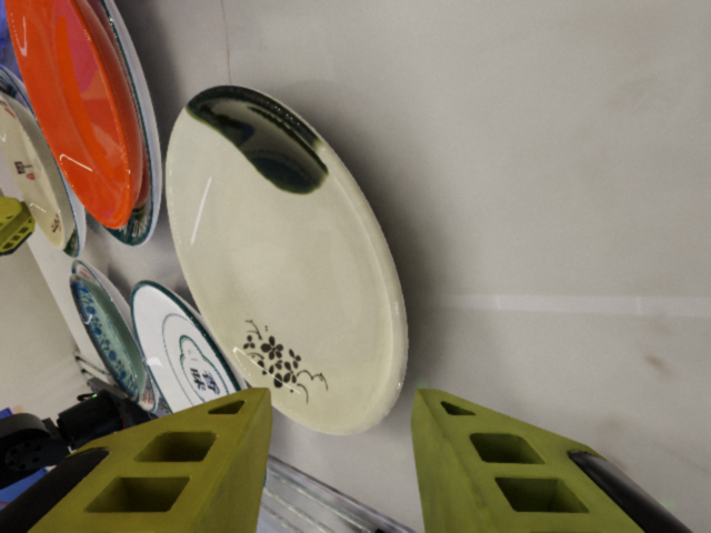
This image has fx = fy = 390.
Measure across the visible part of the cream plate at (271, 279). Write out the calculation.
True span ≈ 14.3 cm
Edge pixels: (201, 91), (369, 428)
Apparent span = sqrt((369 - 201)^2 + (428 - 91)^2) = 377 px
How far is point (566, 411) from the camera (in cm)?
11.8
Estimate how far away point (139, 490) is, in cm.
5.9
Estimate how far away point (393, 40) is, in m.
0.112
